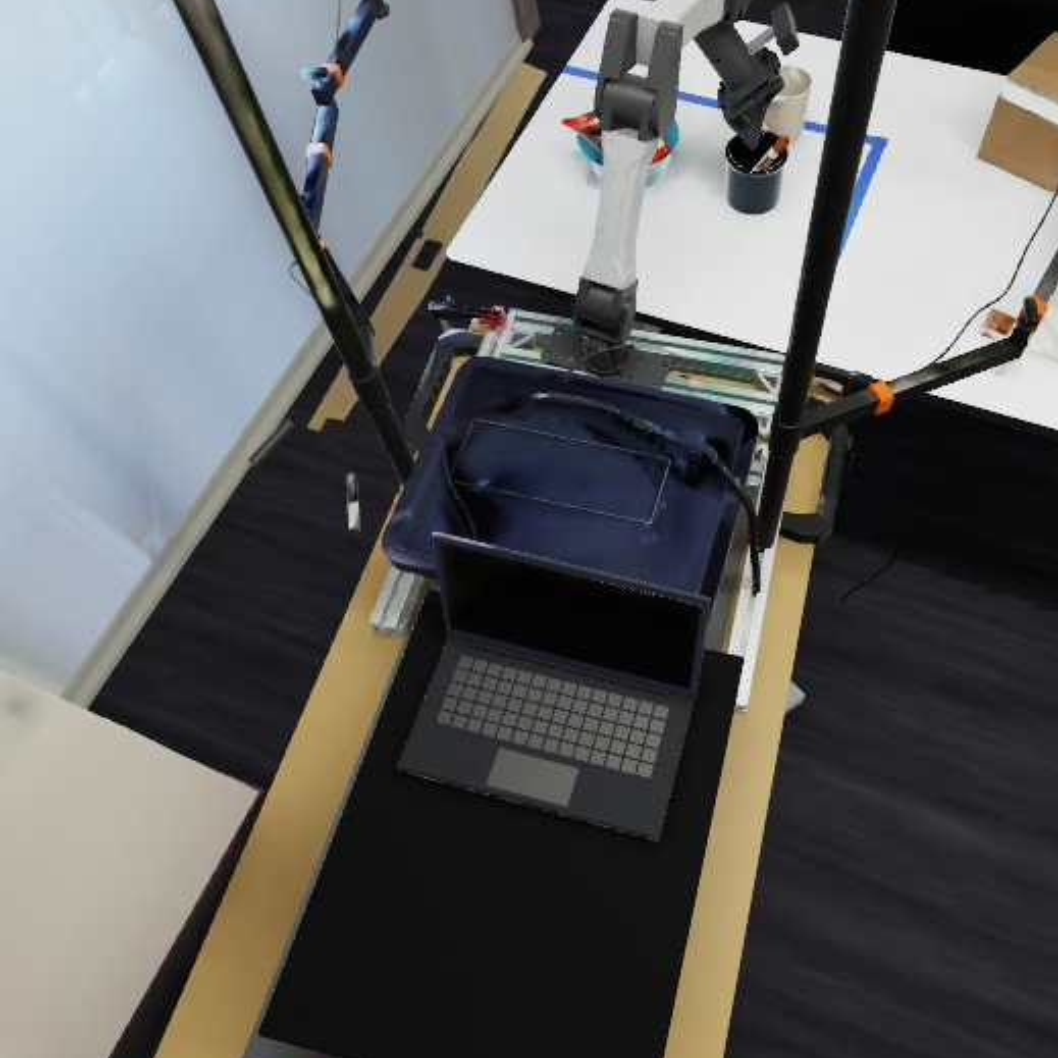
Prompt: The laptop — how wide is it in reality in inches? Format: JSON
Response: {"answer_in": 11.3}

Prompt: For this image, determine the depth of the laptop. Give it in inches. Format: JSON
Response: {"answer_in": 38.9}

